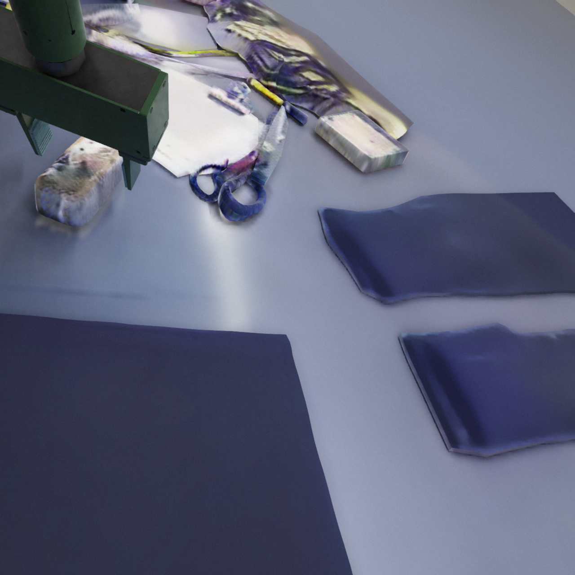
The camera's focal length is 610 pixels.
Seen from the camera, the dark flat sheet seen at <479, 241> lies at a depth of 0.797 m.
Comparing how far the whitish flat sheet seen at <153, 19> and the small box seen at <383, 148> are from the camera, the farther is the whitish flat sheet.
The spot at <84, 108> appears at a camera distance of 0.472 m.
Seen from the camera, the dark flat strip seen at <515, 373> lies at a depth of 0.630 m.
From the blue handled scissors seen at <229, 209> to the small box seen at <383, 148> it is 0.299 m.
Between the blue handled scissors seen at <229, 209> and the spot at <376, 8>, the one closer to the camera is the blue handled scissors seen at <229, 209>.
